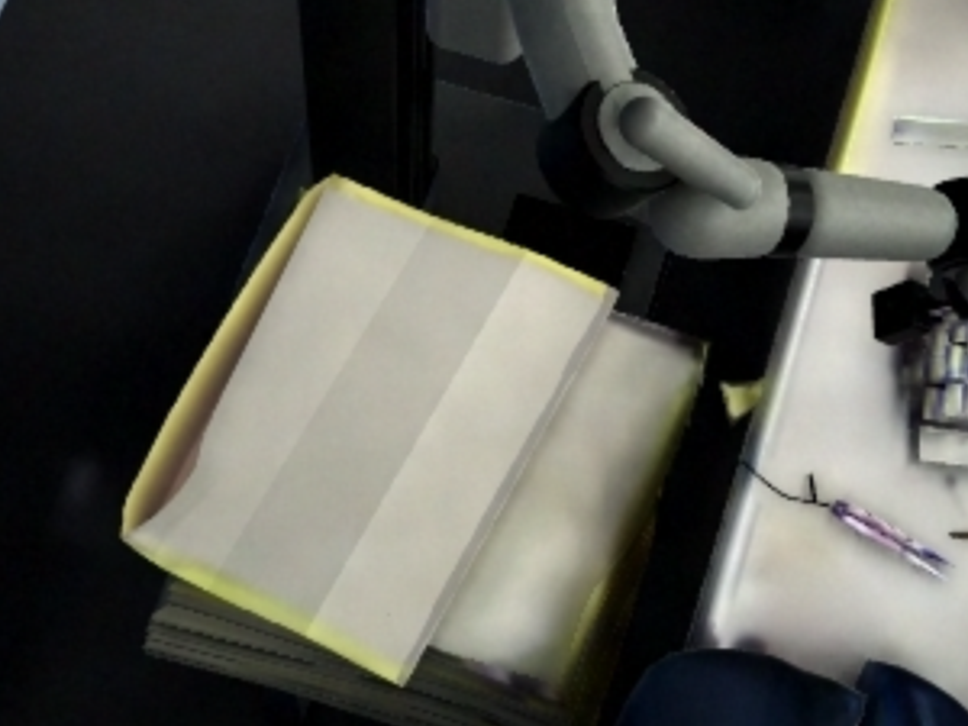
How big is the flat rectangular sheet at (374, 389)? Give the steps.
Physical size ≈ 41.5 cm
Edges: (252, 612), (464, 227)
Size in the image = sqrt((464 - 252)^2 + (612 - 227)^2) = 440 px
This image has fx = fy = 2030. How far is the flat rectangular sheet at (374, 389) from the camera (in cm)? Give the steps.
Depth = focal length * physical size / size in the image = 2030 * 41.5 / 440 = 191.5 cm
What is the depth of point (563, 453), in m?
1.828
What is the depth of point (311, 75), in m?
2.063
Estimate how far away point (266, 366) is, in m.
1.852
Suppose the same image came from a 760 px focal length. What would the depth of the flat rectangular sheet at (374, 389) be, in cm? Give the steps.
Depth = focal length * physical size / size in the image = 760 * 41.5 / 440 = 71.7 cm
